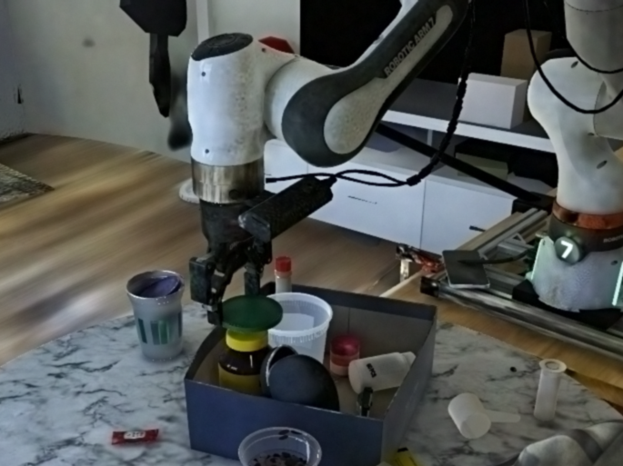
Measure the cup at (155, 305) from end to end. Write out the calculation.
Physical span ≈ 14.5 cm
Edges: (155, 270), (155, 359)
Span in pixels = 359 - 270 = 89 px
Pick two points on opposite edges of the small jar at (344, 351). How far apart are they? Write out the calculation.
Physical span ≈ 6.7 cm
Edges: (344, 335), (344, 378)
Span in pixels = 378 - 335 = 43 px
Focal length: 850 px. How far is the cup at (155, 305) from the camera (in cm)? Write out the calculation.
Distance from the camera = focal length * physical span / span in pixels = 850 * 14.5 / 89 = 138.5 cm
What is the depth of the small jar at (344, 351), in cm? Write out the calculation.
Distance from the camera = focal length * physical span / span in pixels = 850 * 6.7 / 43 = 132.4 cm
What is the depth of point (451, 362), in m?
1.334
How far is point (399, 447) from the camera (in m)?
1.156
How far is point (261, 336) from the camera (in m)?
1.105
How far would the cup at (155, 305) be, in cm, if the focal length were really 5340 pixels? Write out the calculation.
Distance from the camera = focal length * physical span / span in pixels = 5340 * 14.5 / 89 = 870.0 cm
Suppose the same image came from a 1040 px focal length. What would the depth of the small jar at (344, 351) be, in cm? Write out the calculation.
Distance from the camera = focal length * physical span / span in pixels = 1040 * 6.7 / 43 = 162.0 cm
